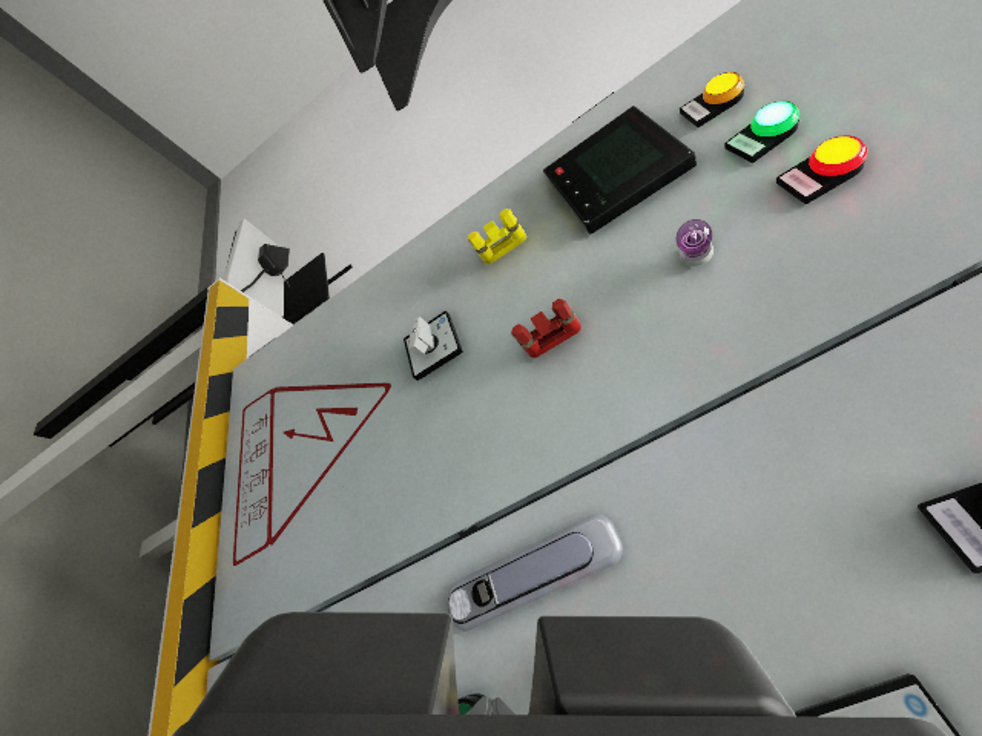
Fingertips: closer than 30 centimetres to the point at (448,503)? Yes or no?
yes

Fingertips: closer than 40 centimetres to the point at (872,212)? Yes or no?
yes

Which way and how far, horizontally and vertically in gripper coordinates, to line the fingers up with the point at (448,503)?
3.1 centimetres to the left and 3.3 centimetres down

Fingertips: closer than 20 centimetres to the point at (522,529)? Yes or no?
yes

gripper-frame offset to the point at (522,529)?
2.0 centimetres to the right, 3.2 centimetres down and 14.6 centimetres forward

